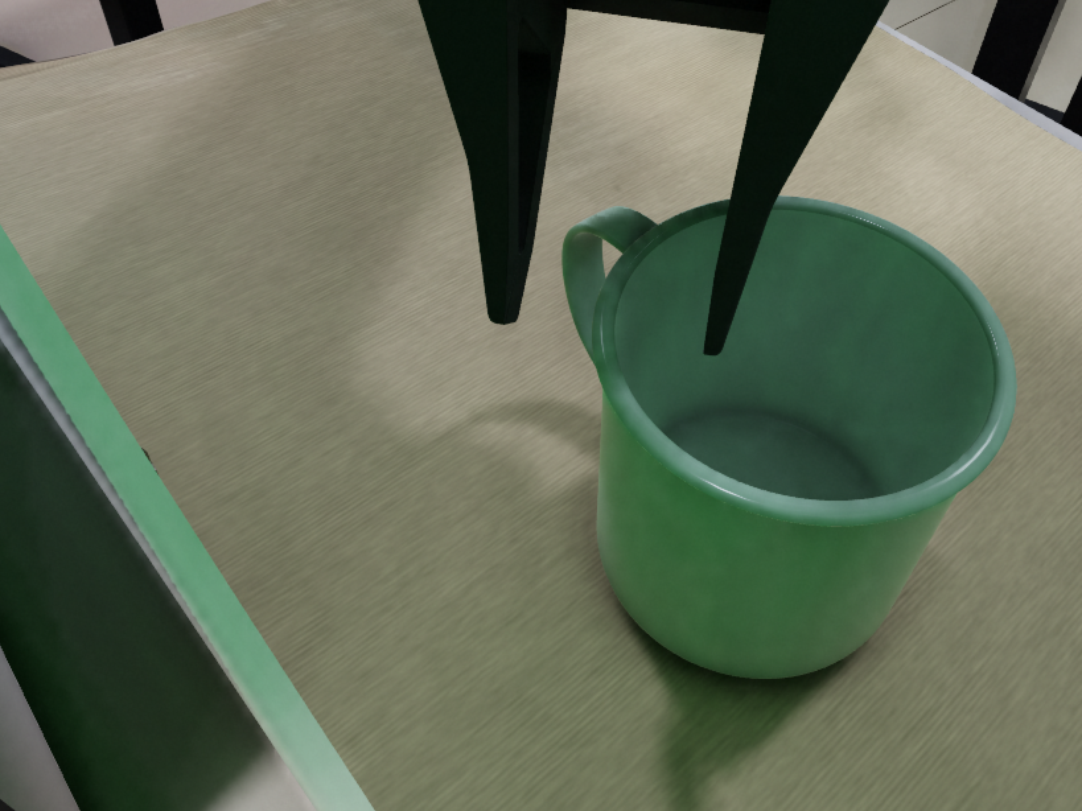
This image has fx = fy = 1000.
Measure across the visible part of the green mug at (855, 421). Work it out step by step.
True size ≈ 8.6 cm
Endpoints: (600, 455), (1015, 400)
Size in pixels = √((1015 - 600)² + (455 - 400)²) = 419 px
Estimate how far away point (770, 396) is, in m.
0.287
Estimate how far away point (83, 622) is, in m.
0.240
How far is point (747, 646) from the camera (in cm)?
22.6
